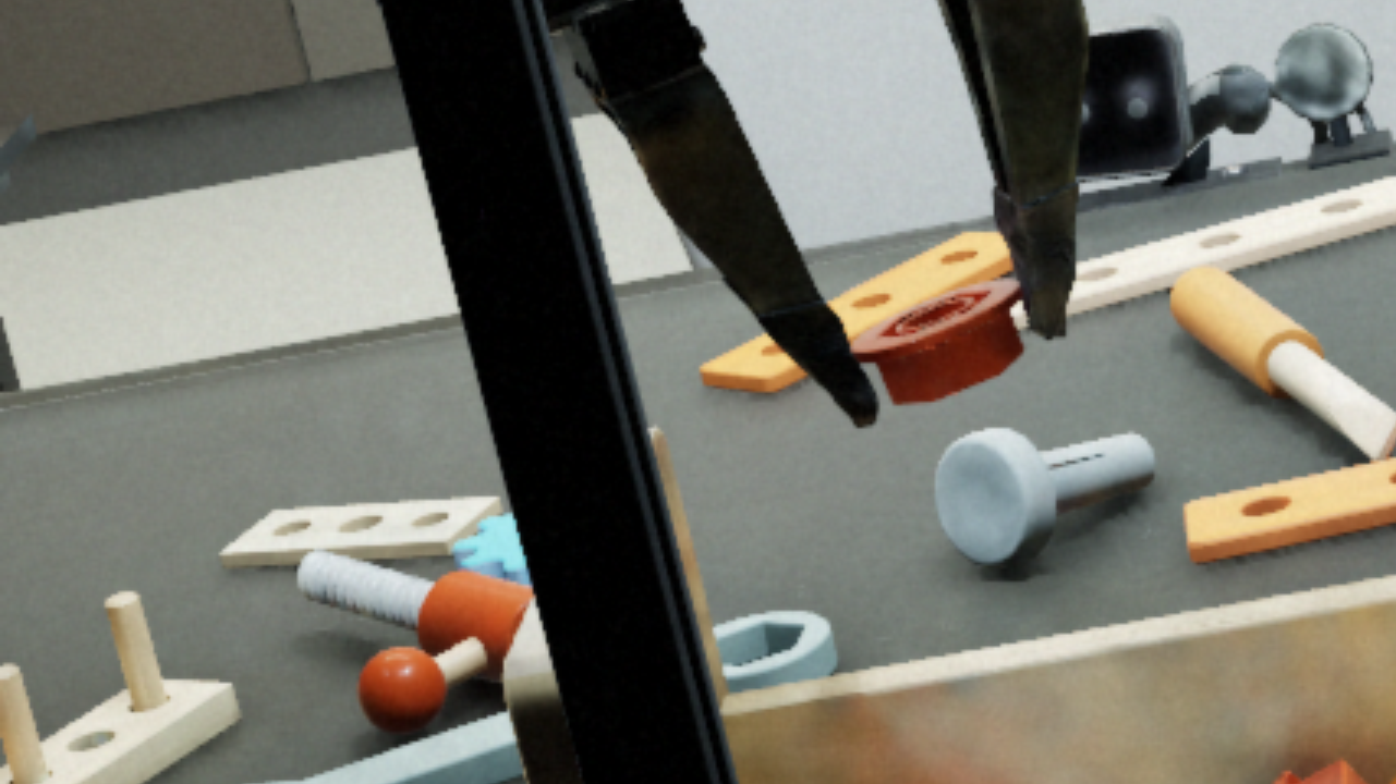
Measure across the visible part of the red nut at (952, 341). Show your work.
Physical span: about 2.7 cm
Edges: (879, 371), (1013, 318)
Apparent span = sqrt((1013 - 879)^2 + (371 - 318)^2) = 144 px
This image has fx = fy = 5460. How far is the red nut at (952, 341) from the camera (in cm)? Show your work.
Depth = focal length * physical span / apparent span = 5460 * 2.7 / 144 = 102.4 cm
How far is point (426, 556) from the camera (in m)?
1.42
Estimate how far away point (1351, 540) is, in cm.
128.7
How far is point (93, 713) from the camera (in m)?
1.33
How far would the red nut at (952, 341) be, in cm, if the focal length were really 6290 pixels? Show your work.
Depth = focal length * physical span / apparent span = 6290 * 2.7 / 144 = 117.9 cm
